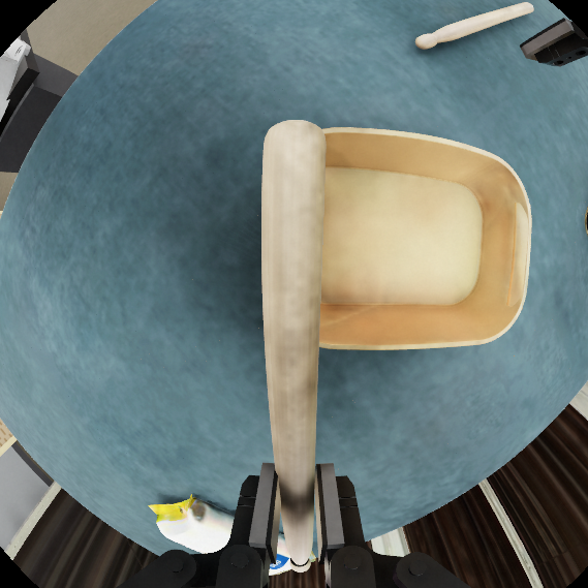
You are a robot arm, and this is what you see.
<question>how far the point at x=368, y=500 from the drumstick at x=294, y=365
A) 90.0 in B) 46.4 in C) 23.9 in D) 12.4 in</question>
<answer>D</answer>
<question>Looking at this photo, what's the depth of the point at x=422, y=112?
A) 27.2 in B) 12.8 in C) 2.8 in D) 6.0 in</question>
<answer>D</answer>
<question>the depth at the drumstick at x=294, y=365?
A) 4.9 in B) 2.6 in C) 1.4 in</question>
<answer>B</answer>
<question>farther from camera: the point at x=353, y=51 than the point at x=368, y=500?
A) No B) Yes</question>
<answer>A</answer>
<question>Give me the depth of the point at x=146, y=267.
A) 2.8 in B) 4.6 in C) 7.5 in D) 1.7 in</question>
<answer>C</answer>
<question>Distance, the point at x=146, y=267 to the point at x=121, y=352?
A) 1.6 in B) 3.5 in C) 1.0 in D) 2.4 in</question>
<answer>B</answer>
